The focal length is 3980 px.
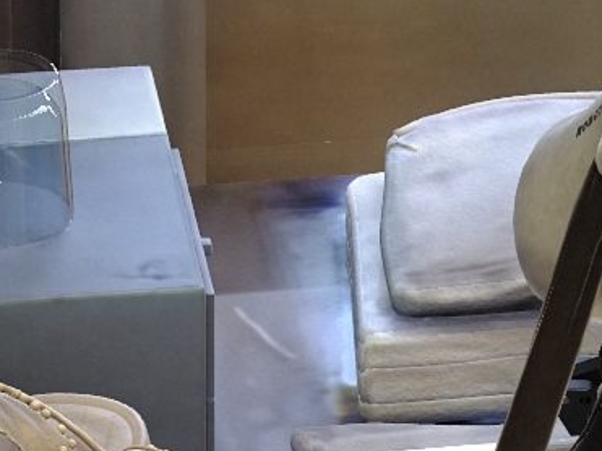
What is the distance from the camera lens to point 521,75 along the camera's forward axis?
2.63 m

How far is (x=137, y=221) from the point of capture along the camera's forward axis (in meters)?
2.07

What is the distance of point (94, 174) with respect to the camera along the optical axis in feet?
6.94

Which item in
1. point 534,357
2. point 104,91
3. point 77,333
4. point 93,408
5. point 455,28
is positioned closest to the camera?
point 534,357

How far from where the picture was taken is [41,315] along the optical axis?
2005 millimetres

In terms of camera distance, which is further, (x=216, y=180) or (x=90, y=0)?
(x=216, y=180)

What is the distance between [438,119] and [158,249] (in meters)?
0.28

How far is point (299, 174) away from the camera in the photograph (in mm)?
2644

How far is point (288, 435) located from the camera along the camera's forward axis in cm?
215.0

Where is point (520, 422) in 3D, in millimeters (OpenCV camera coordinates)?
(95, 85, 1723)

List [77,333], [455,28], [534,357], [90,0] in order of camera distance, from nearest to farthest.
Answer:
[534,357], [77,333], [90,0], [455,28]

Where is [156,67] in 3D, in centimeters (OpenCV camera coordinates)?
(-9.1, -9.9, 250.0)

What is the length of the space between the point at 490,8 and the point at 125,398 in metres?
0.65

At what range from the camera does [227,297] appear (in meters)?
2.28

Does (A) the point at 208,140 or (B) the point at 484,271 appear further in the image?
(A) the point at 208,140

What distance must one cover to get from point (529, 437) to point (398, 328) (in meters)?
0.41

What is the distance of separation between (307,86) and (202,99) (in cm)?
8.7

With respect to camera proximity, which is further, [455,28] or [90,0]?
[455,28]

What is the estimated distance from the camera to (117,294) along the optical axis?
6.583 feet

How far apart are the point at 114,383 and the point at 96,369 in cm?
1.3

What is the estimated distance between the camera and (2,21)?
7.889 ft

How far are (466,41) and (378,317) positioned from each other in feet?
1.66

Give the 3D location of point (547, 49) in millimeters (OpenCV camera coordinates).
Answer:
(163, -116, 2629)
